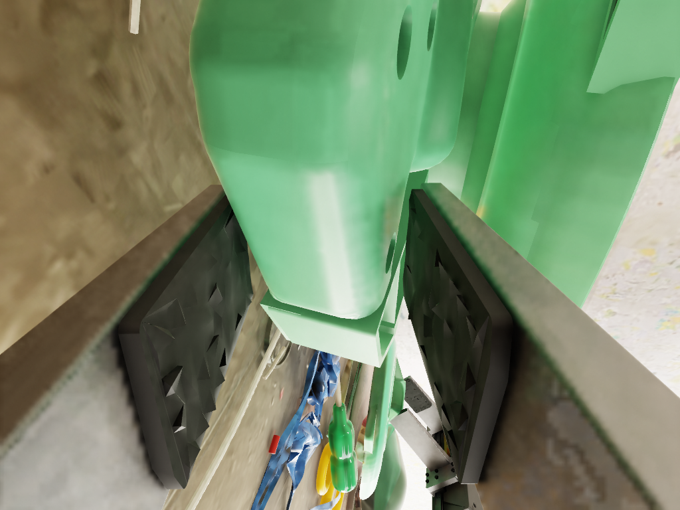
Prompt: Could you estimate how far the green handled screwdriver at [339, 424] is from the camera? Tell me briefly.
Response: The camera is 12.1 inches from the green handled screwdriver at [339, 424].

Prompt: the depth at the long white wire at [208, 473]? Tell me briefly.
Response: Estimated at 5.2 inches.

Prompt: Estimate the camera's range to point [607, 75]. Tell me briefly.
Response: Roughly 2.7 inches.

